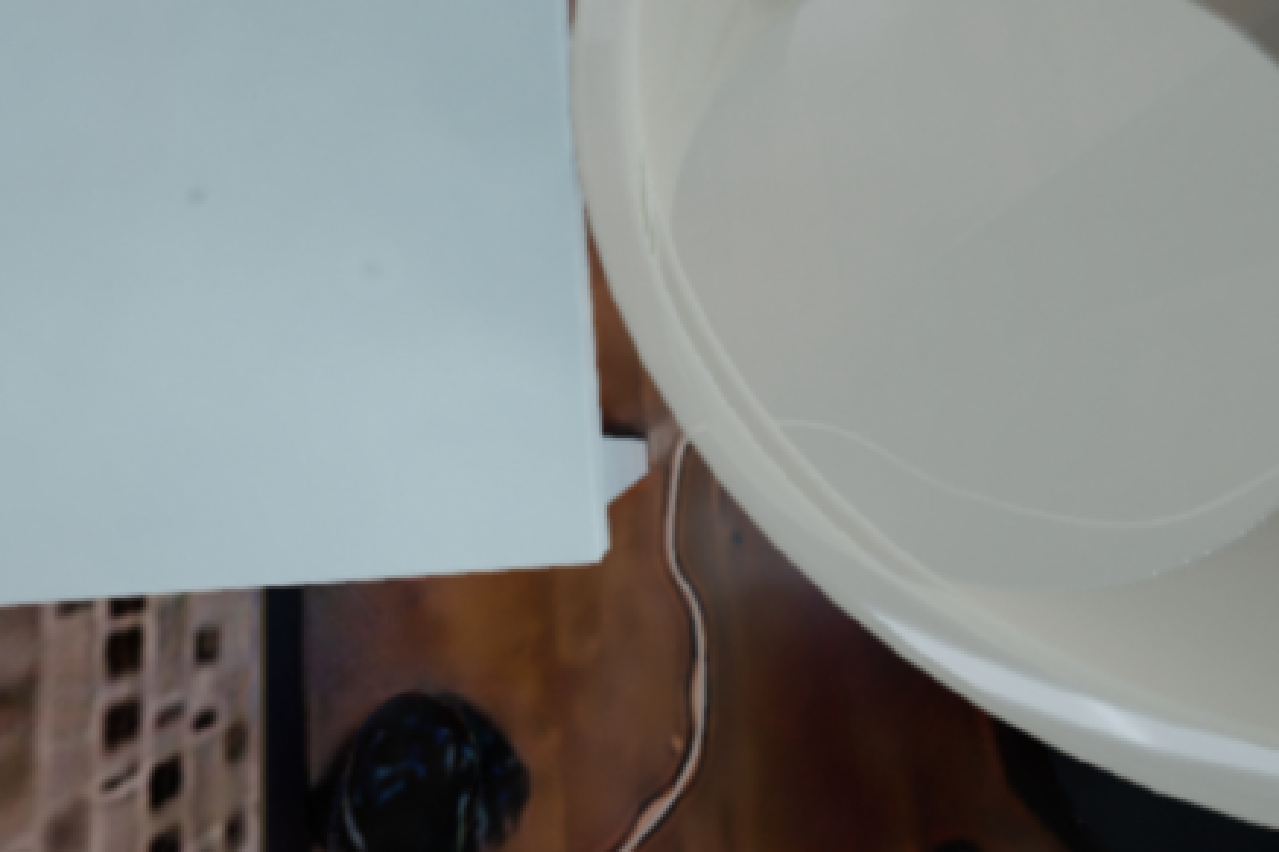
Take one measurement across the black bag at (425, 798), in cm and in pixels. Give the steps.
Actual span ≈ 19.4 cm
Opposite edges: (345, 773), (475, 814)
Span in the image = √((475 - 345)² + (814 - 773)²) = 136 px
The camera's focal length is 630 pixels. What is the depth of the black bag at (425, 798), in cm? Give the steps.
Distance = focal length · actual span / span in the image = 630 · 19.4 / 136 = 89.9 cm
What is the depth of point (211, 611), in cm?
83.7
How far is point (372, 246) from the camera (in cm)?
25.8
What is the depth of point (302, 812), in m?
0.963
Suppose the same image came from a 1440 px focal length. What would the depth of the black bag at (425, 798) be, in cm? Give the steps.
Distance = focal length · actual span / span in the image = 1440 · 19.4 / 136 = 205.4 cm
